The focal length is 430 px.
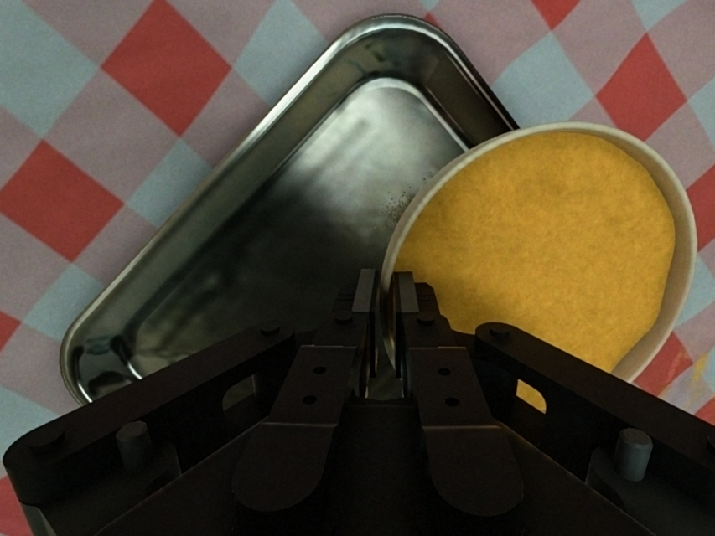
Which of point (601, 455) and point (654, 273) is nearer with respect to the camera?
point (601, 455)

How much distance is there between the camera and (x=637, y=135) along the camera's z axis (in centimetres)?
22.9

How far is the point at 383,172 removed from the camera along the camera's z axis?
0.218m

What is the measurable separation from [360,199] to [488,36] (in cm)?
10.1

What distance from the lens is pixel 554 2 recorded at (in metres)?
0.202

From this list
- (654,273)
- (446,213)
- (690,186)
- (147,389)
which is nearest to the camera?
(147,389)

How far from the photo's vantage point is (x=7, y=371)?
228 mm

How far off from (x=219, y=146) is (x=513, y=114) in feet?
0.487

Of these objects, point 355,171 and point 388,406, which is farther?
point 355,171

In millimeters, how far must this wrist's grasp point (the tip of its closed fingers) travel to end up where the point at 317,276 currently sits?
86

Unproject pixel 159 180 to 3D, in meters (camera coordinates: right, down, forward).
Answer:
(-0.093, -0.041, 0.207)

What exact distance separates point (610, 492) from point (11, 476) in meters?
0.098

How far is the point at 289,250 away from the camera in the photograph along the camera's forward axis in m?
0.225

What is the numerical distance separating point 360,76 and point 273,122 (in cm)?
4.8

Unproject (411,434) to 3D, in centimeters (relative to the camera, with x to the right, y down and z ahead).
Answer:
(1.0, 2.9, 7.5)

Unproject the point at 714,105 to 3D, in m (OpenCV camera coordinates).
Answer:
(0.202, -0.092, 0.230)

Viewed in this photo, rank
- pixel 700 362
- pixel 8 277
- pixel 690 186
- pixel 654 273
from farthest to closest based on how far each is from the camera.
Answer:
pixel 700 362
pixel 690 186
pixel 8 277
pixel 654 273

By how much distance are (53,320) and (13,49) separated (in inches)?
4.82

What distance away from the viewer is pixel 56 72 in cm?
18.8

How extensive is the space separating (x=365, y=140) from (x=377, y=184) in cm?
2.3

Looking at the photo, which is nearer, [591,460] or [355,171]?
[591,460]

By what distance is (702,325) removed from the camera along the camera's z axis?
279 millimetres

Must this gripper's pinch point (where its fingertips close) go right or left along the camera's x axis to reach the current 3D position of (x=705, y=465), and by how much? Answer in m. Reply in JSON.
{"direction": "right", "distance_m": 0.044}

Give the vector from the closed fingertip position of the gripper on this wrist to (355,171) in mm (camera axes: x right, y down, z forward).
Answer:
(-11, -61, 64)

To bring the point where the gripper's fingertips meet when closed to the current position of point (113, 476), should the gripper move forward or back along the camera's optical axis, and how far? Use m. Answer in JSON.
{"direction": "back", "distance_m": 0.073}

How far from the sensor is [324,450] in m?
0.061

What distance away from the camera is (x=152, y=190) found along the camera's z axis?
20.8 cm
